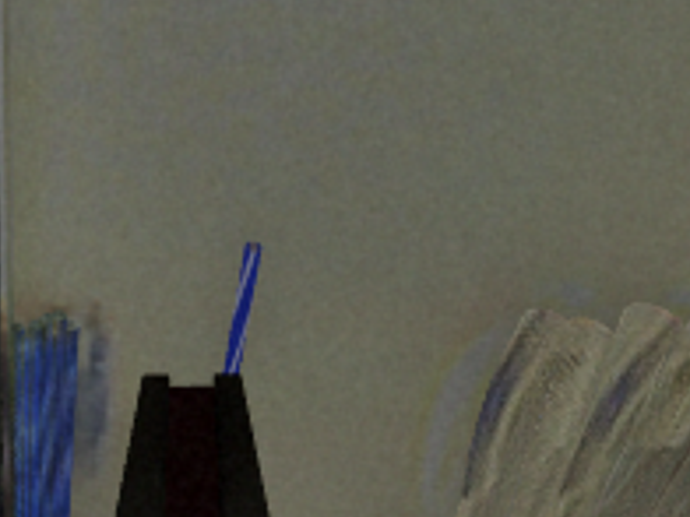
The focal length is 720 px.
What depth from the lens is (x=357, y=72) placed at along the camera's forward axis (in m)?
0.11

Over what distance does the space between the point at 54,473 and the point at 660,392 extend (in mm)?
118

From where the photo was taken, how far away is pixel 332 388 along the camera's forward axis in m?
0.15

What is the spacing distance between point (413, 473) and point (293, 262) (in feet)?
0.20

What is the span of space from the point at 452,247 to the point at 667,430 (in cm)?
5.3

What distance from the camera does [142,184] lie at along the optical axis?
0.381 feet

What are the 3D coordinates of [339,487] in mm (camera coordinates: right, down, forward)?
(-3, 49, 163)

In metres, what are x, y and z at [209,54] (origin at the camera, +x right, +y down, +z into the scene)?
(-0.021, -0.031, 0.107)

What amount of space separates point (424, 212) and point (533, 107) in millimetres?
24

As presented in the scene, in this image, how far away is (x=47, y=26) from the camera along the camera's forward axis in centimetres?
9.9

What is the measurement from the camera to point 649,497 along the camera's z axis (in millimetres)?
160

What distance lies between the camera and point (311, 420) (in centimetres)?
15.1

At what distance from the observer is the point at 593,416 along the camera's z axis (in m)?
0.15

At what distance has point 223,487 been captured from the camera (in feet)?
0.24

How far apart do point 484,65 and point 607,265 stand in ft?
0.15

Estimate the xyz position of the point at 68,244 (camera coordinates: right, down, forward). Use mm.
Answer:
(-49, -2, 120)

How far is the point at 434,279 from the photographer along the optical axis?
137 mm

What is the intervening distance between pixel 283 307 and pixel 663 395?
0.07 metres
